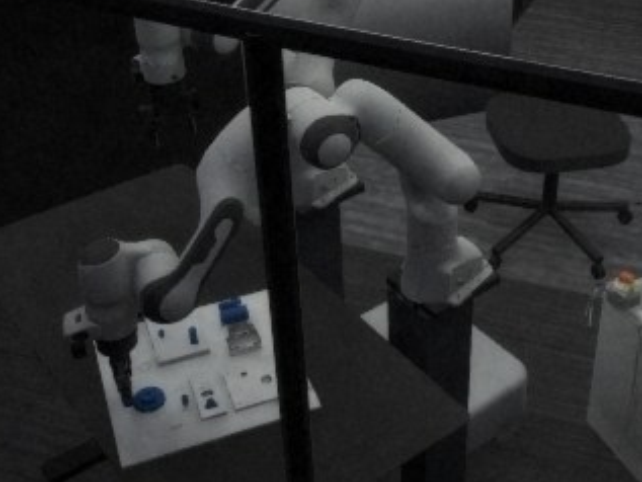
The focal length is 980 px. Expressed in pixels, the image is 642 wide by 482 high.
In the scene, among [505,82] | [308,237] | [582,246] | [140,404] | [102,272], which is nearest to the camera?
[505,82]

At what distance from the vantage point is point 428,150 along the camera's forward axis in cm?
192.5

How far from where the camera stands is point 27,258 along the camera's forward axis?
7.963 ft

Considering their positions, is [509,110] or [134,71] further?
[509,110]

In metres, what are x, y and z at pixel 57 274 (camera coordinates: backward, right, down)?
(-2.370, -0.607, 0.074)

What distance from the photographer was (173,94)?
84.24 inches

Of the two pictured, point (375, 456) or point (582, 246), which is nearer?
point (375, 456)

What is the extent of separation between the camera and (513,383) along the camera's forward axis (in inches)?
106.98

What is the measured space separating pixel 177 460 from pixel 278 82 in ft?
4.63

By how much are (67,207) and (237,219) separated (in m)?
0.96

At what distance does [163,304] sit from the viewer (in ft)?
5.75

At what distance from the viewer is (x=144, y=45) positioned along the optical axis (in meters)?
2.07

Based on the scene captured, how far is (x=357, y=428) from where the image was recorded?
193.1 centimetres

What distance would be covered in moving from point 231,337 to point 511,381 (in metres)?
0.95

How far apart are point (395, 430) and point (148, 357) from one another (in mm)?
552

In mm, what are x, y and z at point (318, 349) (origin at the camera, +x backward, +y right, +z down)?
(-2113, -2, 228)

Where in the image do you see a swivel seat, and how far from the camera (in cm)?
[535, 138], 325.5 cm

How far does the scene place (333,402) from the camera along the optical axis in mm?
1990
